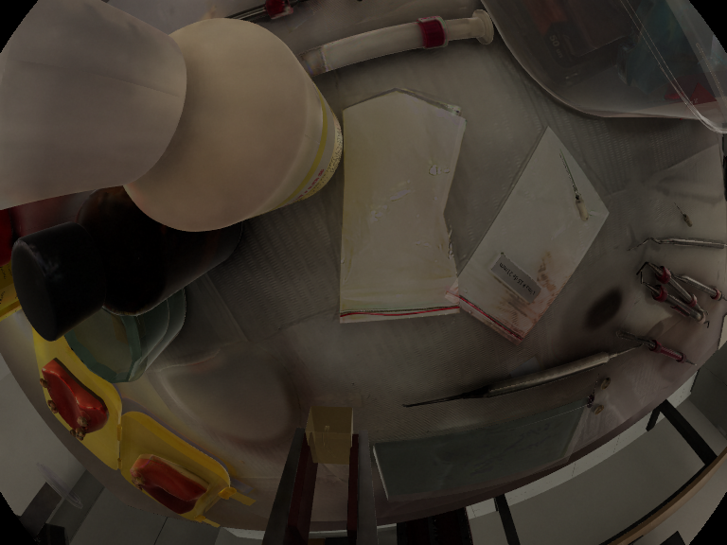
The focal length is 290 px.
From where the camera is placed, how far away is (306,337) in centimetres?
13.2

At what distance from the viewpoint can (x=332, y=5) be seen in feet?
0.276

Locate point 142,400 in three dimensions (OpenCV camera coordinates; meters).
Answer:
(-0.164, 0.095, 0.158)

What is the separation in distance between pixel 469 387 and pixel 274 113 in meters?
0.149

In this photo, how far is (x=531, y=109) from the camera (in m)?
0.096

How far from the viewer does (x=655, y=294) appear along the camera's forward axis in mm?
113

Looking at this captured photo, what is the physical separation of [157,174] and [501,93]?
12.1cm

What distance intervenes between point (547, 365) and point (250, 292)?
16.0 centimetres

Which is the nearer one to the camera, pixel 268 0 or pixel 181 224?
pixel 181 224

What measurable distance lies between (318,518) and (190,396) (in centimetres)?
16.9

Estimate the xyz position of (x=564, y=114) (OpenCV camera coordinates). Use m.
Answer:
(0.089, -0.070, 0.095)

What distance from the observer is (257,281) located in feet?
0.406

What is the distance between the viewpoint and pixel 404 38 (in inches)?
3.13

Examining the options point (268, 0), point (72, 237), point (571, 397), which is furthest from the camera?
point (571, 397)

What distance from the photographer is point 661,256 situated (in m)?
0.112

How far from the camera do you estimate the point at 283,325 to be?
0.131m
